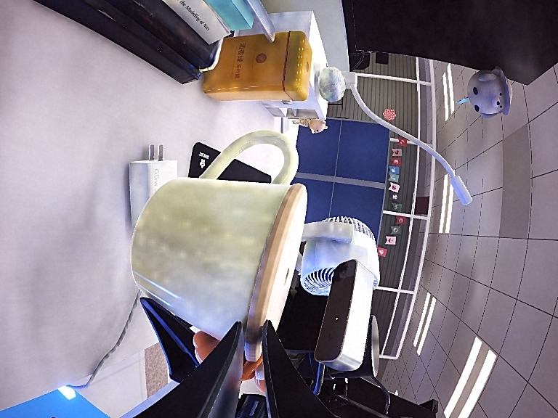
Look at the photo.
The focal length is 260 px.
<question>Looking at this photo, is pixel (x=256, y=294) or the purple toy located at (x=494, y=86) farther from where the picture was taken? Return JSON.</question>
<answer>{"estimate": "purple toy located at (x=494, y=86)"}</answer>
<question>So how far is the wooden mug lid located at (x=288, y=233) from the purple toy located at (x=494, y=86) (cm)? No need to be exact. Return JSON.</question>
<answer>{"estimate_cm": 35}</answer>
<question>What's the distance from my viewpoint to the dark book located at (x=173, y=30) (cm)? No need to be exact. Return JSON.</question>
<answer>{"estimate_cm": 18}</answer>
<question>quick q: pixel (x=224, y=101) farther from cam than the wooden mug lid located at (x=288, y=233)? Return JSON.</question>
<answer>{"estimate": true}</answer>
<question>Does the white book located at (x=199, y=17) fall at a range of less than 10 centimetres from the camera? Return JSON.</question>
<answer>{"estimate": false}</answer>
